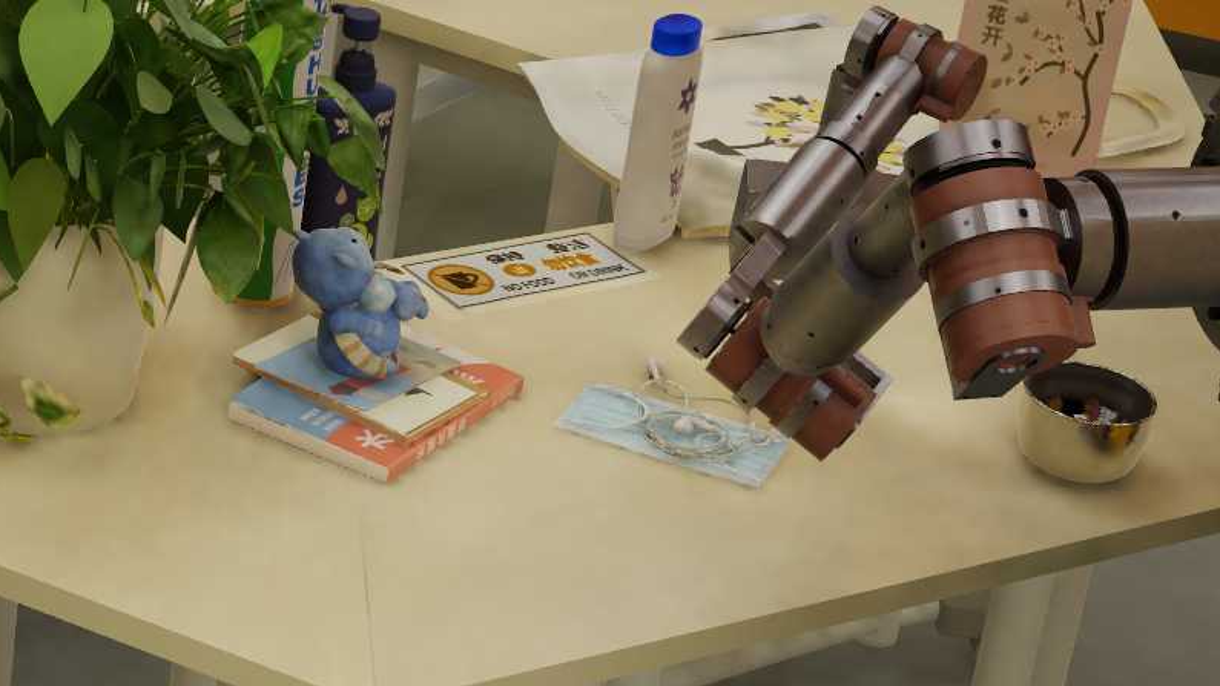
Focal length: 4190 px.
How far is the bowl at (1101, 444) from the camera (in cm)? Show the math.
Actual size ~ 10.6 cm
Opposite edges: (1019, 406), (1147, 438)
Size in the image = sqrt((1147 - 1019)**2 + (438 - 406)**2) = 132 px
Depth = focal length * actual size / size in the image = 4190 * 10.6 / 132 = 336.5 cm
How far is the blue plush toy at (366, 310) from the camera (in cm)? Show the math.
Actual size ~ 12.2 cm
Opposite edges: (340, 227), (387, 374)
Size in the image = sqrt((387 - 340)**2 + (374 - 227)**2) = 154 px
Depth = focal length * actual size / size in the image = 4190 * 12.2 / 154 = 331.9 cm
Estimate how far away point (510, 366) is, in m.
3.434
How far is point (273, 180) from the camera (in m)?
3.181
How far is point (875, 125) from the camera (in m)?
3.161
